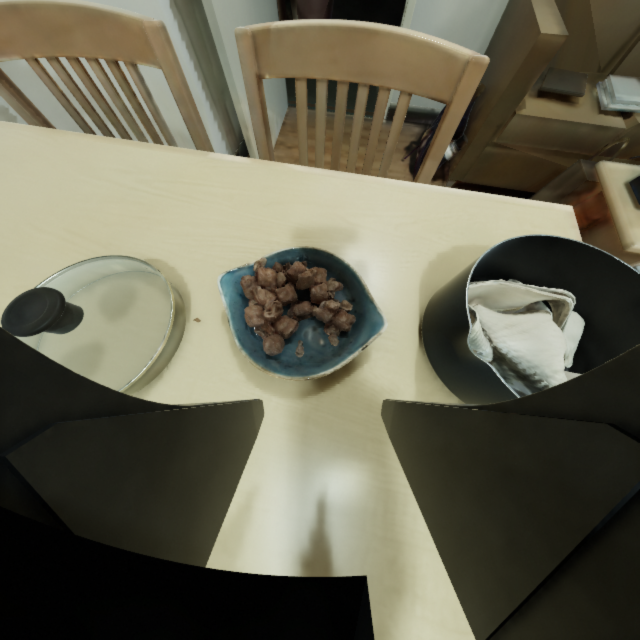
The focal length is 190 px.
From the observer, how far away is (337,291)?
276 millimetres

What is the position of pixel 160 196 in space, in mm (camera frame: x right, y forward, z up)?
(-294, 346, 228)

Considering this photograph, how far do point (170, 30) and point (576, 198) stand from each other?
2.174m

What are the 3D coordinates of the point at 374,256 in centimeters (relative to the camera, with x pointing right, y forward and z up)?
(8.9, 30.6, 10.3)

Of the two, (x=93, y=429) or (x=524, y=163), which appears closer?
(x=93, y=429)

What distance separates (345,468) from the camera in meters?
0.215

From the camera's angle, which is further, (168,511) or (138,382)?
(138,382)

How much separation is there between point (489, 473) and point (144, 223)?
48.9cm

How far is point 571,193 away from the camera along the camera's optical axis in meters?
1.023

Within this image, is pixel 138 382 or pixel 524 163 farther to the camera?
pixel 524 163

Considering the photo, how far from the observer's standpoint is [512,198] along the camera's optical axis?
13.64 inches

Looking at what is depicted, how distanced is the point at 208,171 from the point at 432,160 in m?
0.495

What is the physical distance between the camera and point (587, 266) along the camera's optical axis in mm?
215

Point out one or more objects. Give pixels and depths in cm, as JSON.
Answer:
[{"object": "blue bowl", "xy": [325, 357], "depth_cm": 24.4}, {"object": "chair", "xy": [339, 48], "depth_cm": 36.0}]

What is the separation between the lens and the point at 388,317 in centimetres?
27.2

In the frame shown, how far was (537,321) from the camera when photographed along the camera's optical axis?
0.194 meters

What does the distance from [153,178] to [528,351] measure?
630 mm

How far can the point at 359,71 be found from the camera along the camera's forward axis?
37.8cm
